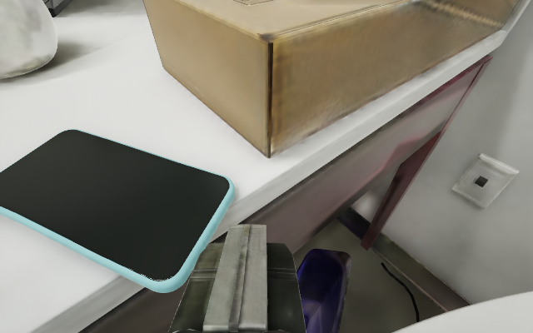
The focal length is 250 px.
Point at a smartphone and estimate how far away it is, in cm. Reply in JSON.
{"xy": [97, 215], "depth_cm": 13.2}
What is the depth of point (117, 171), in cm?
15.4
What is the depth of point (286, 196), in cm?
19.9
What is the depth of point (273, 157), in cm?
17.7
